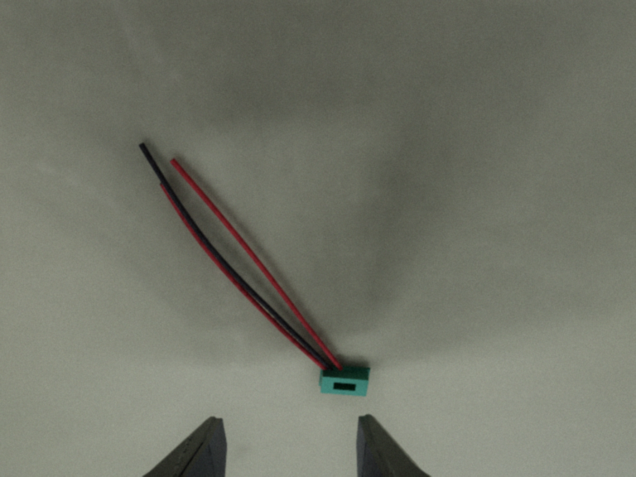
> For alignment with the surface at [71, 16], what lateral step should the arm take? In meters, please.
0.038 metres to the left.
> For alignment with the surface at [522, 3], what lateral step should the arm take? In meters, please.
0.043 metres to the right.
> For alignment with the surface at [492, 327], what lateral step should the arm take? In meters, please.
0.048 metres to the right.
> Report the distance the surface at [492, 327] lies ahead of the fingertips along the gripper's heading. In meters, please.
Approximately 0.022 metres.
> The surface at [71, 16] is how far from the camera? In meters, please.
Approximately 0.121 metres.
